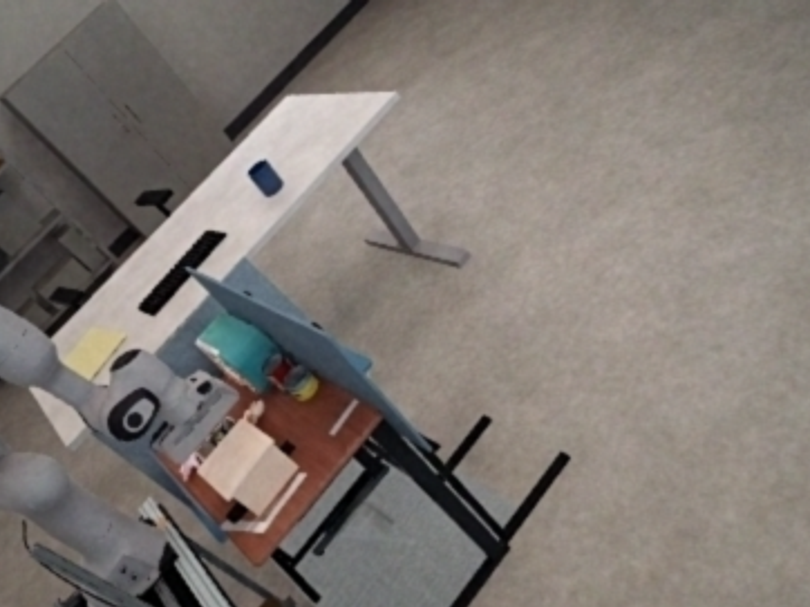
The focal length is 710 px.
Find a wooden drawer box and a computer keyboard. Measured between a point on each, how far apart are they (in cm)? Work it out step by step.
Wooden drawer box: pixel (236, 469), depth: about 144.0 cm
Computer keyboard: pixel (155, 303), depth: about 224.7 cm
Offset in the image plane: about 57.2 cm
Depth offset = 224.7 - 144.0 = 80.7 cm
Total distance = sqrt(offset in the image plane^2 + depth offset^2) = sqrt(57.2^2 + 80.7^2) = 98.9 cm
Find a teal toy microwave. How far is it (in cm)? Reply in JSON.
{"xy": [233, 355], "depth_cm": 165.0}
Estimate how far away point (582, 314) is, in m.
2.251
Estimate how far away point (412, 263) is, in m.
2.956
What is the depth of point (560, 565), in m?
1.764
